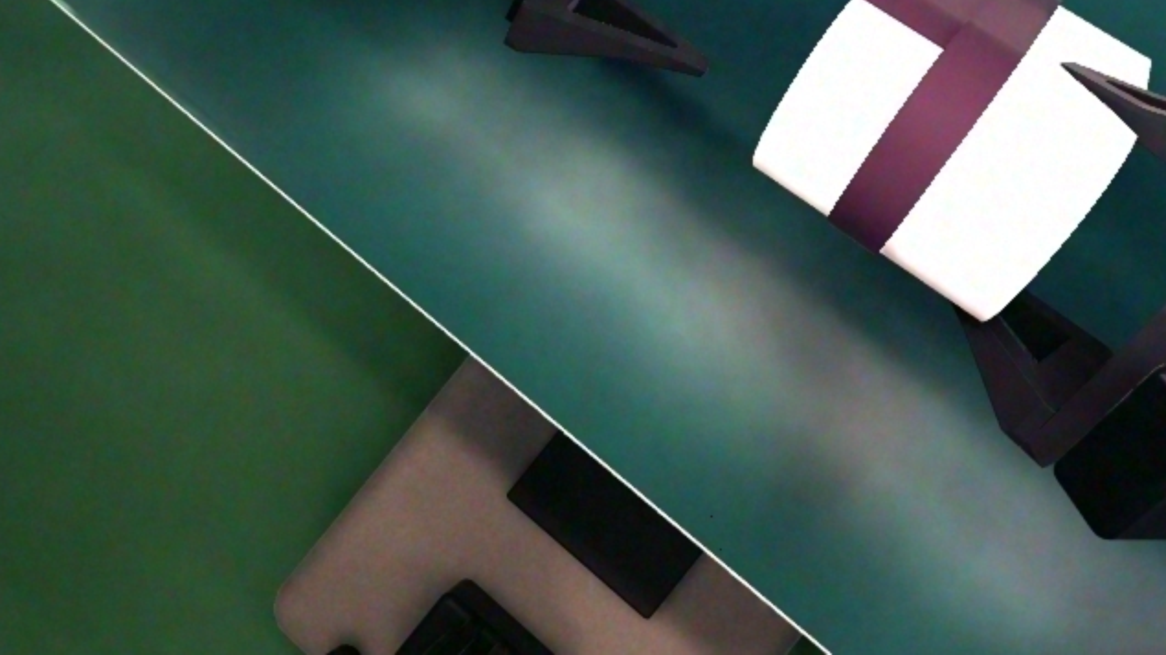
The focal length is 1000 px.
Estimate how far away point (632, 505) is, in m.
1.061
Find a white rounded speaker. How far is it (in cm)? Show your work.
Pixel: (913, 61)
Edge pixels: (825, 33), (1089, 209)
Apparent size = √((1089 − 825)² + (209 − 33)²) = 317 px
Real size ≈ 9.2 cm
Depth = focal length × real size / apparent size = 1000 × 9.2 / 317 = 29.0 cm
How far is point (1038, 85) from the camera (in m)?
0.298
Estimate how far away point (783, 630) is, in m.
1.038
